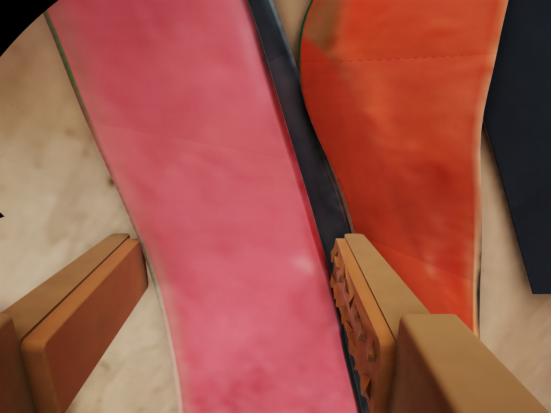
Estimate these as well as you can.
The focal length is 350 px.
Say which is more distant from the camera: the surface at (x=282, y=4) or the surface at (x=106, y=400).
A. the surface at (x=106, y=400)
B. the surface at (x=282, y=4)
A
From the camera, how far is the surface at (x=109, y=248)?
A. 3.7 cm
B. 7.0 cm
B
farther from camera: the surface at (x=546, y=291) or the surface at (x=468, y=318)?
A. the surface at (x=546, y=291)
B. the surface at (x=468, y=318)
A
